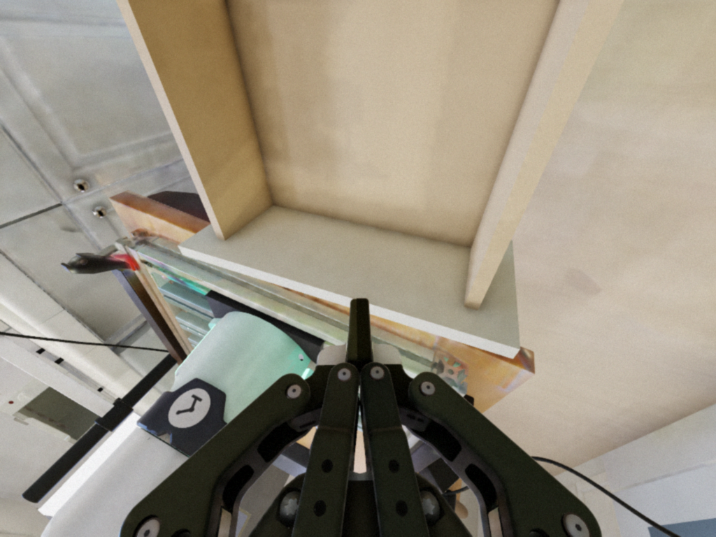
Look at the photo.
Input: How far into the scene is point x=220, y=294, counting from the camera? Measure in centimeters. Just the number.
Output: 34.8
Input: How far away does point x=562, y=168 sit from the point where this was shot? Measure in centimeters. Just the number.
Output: 81.8
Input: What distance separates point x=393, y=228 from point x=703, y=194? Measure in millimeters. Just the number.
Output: 1036
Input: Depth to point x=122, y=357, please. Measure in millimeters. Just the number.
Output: 881
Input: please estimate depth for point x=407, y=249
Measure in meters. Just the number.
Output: 0.276
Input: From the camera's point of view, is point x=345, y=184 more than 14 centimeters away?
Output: yes
